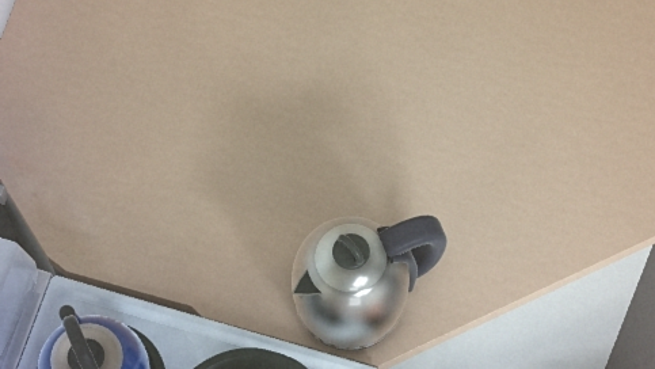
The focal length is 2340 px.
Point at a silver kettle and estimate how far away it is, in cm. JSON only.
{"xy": [381, 303], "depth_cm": 330.4}
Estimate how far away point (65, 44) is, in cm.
361.1
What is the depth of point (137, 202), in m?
3.518
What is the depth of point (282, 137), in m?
3.567
